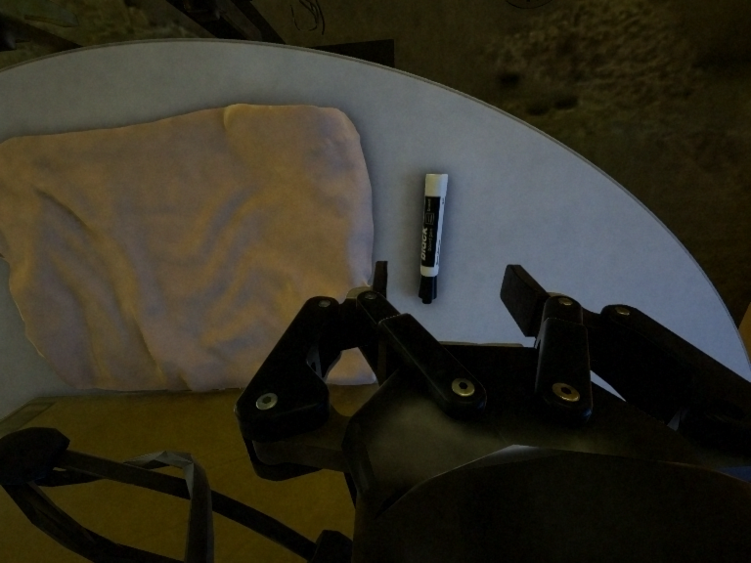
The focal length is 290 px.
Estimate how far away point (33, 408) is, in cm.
36.2
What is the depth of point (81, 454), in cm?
9.9
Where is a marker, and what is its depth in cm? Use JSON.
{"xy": [438, 207], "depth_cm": 25.5}
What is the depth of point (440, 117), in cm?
24.5
